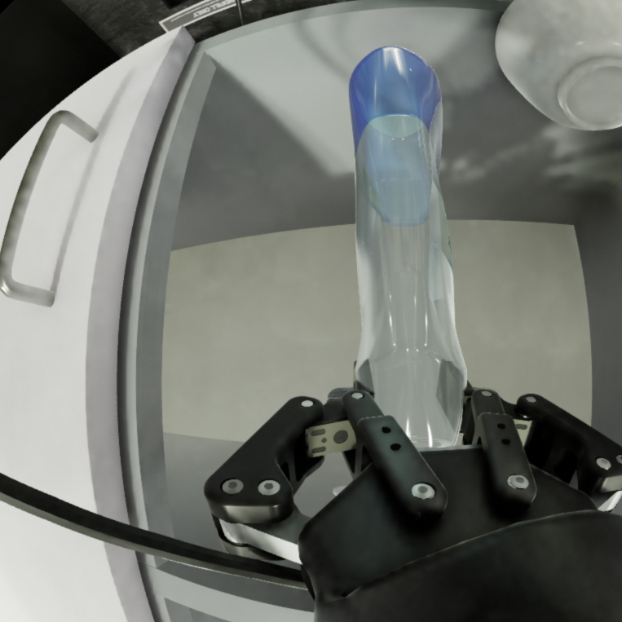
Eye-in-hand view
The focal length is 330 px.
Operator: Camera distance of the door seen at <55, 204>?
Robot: about 14.6 cm
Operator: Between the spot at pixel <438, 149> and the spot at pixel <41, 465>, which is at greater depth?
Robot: the spot at pixel <438, 149>
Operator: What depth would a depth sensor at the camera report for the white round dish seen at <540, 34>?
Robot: about 10.2 cm
